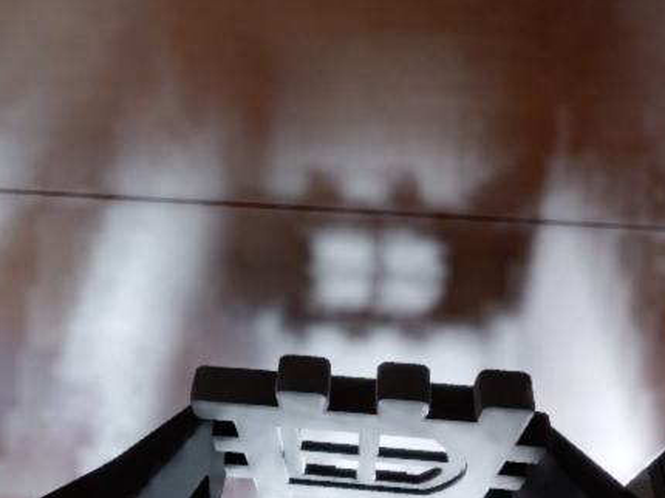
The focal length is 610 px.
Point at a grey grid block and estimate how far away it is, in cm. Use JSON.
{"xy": [491, 467], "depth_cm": 9.7}
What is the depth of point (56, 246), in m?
0.096
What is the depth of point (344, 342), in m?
0.112
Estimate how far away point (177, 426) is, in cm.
9.0
